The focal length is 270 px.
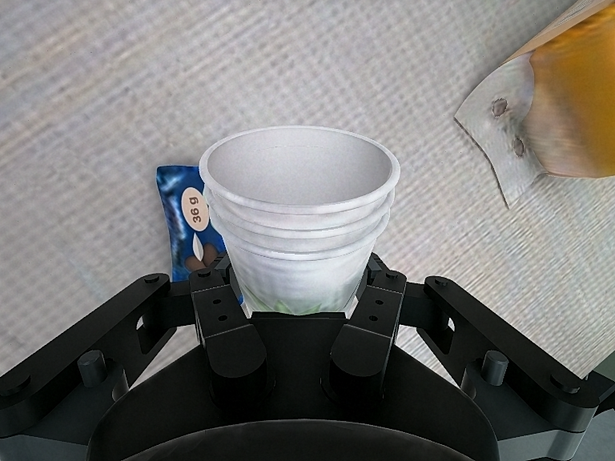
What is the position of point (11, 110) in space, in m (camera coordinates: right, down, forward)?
(-0.210, -0.085, 0.189)

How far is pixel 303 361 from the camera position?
68mm

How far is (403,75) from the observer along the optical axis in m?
0.242

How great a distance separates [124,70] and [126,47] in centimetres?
1.7

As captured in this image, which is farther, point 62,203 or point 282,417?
point 62,203

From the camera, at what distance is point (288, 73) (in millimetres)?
223

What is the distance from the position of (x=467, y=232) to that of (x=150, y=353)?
0.289m

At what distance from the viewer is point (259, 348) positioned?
6.1cm

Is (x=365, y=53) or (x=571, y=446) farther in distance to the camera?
(x=365, y=53)

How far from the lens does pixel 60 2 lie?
0.187 metres

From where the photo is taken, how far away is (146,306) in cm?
9.2

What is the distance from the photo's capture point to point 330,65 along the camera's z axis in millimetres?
229

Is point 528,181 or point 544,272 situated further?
point 544,272

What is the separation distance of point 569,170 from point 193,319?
33.9 cm

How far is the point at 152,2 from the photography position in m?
0.198

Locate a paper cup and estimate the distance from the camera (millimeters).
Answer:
(359,178), 118 millimeters

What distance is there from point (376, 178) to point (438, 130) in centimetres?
19.4

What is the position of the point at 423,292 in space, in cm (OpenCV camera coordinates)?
(4.7, 2.5, 10.9)
